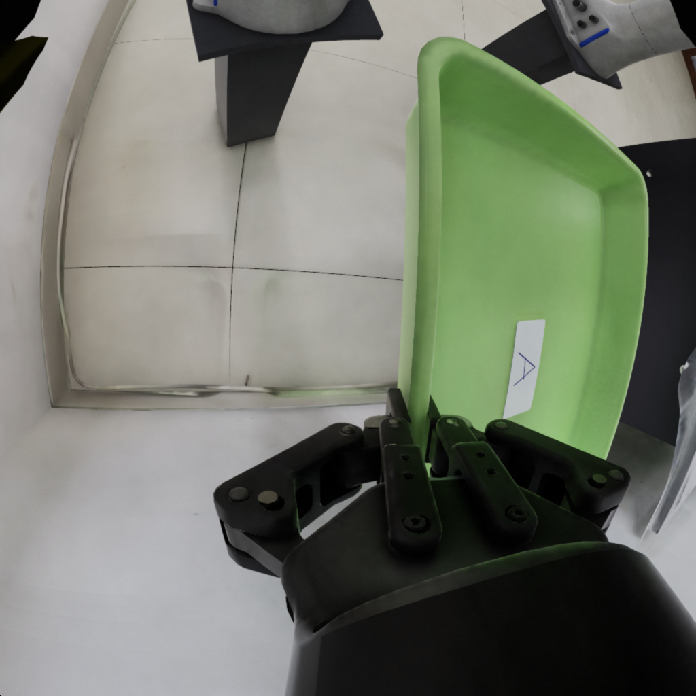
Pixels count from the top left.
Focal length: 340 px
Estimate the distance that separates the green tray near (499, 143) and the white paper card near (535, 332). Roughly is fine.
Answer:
approximately 0.14 metres
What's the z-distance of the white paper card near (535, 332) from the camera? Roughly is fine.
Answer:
approximately 0.22 metres
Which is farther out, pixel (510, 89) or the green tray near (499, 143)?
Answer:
the green tray near (499, 143)
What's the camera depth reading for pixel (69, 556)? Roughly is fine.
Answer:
approximately 0.23 metres
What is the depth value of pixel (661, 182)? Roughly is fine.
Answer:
approximately 0.27 metres
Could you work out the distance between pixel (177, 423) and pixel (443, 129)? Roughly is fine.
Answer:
approximately 0.63 metres
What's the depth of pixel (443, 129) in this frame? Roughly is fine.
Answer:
approximately 0.16 metres
